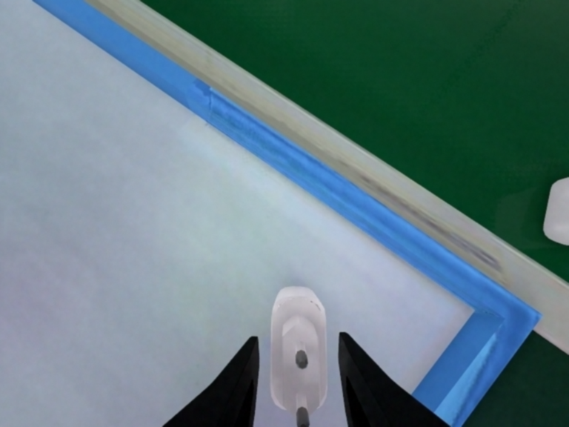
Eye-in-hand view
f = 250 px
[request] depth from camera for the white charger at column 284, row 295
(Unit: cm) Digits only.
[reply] 12.4
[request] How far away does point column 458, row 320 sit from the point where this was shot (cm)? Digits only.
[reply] 15.7
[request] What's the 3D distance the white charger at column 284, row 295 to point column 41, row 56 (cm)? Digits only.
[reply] 27.3
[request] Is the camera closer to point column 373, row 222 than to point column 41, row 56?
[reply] Yes.
